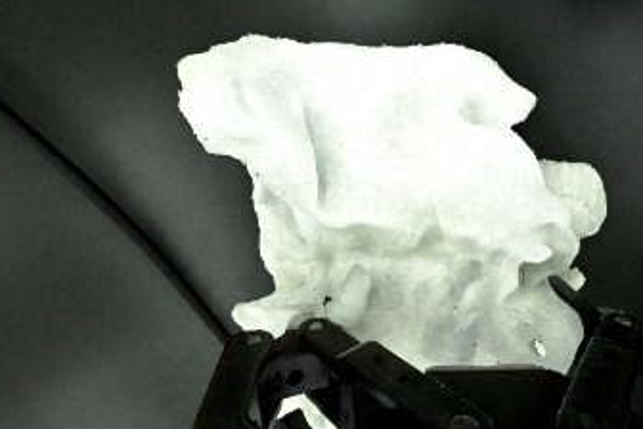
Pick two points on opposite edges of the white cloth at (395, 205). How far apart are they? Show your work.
True size ≈ 14.7 cm
Opposite edges: (252, 198), (606, 216)
Apparent size = √((606 − 252)² + (216 − 198)²) = 354 px
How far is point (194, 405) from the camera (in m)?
0.222
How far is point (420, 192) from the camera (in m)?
0.132
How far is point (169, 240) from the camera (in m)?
0.182
